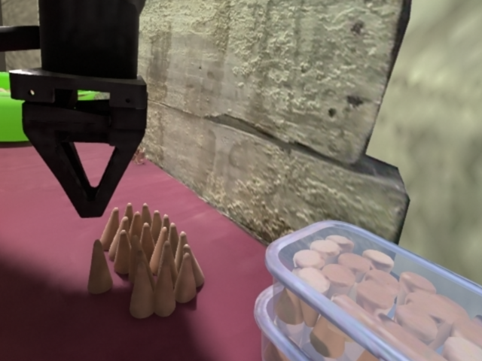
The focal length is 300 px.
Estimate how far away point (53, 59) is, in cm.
17.0
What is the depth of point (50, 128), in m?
0.172
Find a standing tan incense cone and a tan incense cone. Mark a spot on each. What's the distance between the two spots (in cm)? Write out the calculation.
Standing tan incense cone: pixel (184, 293), depth ≈ 22.8 cm
Tan incense cone: pixel (99, 269), depth ≈ 23.0 cm
Difference across the image ≈ 6.8 cm
Depth difference = 23.0 − 22.8 = 0.2 cm
Total distance = √(difference across the image² + depth difference²) = √(6.8² + 0.2²) = 6.8 cm
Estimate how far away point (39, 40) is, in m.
0.178
